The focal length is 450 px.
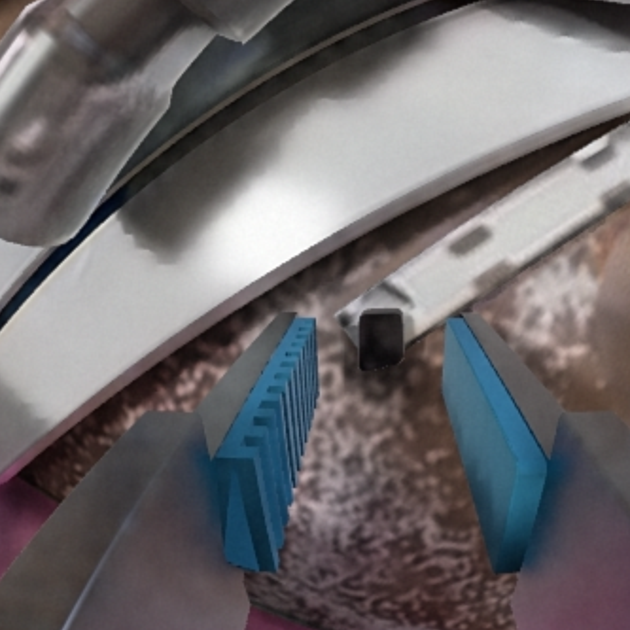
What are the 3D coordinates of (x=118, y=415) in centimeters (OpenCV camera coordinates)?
(-6.0, 2.8, 12.4)

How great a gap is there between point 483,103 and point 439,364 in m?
0.059

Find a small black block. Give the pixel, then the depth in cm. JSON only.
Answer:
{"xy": [371, 324], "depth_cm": 9.3}

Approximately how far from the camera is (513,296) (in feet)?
0.311

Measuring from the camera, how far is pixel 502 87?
0.242 ft

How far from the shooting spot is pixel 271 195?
8.7cm

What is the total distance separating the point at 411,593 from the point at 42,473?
0.138 metres

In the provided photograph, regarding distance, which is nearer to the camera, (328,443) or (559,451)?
(559,451)

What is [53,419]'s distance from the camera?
0.358 ft

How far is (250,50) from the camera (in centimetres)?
8.7

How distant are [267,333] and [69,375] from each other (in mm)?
67

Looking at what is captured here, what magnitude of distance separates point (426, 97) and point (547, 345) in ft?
0.205

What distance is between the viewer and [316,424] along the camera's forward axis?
111mm

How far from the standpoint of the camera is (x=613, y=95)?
2.65 inches

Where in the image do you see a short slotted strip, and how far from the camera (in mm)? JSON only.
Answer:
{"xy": [587, 192], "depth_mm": 83}

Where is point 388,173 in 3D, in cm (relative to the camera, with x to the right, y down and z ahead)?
(1.3, -2.7, 8.1)

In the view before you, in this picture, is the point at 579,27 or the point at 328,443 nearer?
the point at 579,27

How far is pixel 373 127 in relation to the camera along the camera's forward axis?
3.19 inches

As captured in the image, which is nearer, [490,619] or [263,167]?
[263,167]
